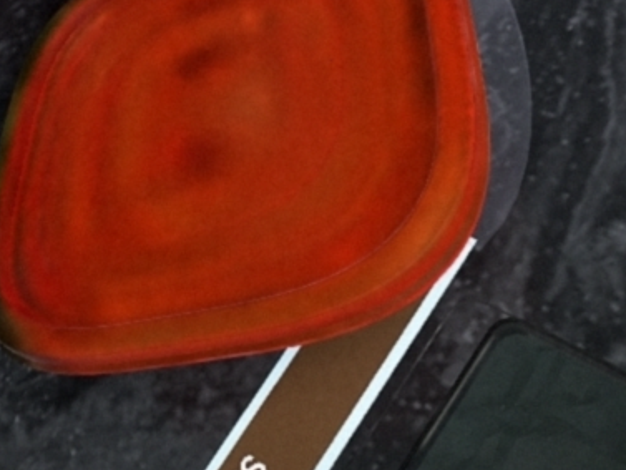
what is distance of the point at 178,381 to the camera
[cm] Digits only.
23
In this picture, how far from the camera is the point at 324,29 in cm? Digits only.
21
From this vantage point, how far off is the point at 178,367 in cm? Digits only.
23
